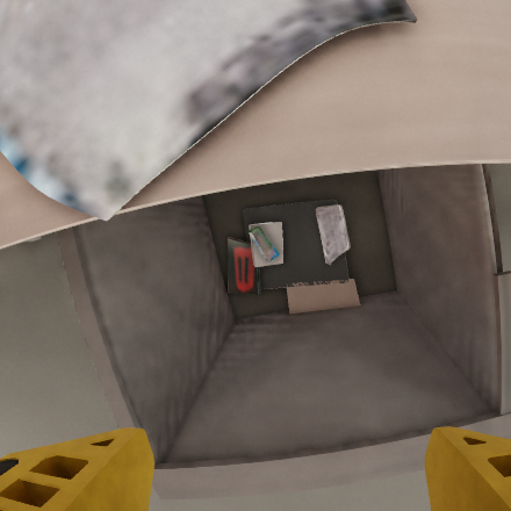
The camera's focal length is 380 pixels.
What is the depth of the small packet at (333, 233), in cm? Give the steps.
Actual size ≈ 11.0 cm
Endpoints: (328, 205), (338, 256)
Size in pixels = sqrt((338 - 328)^2 + (256 - 205)^2) = 52 px
Depth = focal length * actual size / size in pixels = 380 * 11.0 / 52 = 80.4 cm
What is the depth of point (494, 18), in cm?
15.3
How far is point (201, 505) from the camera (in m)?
1.27
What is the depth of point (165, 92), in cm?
16.9
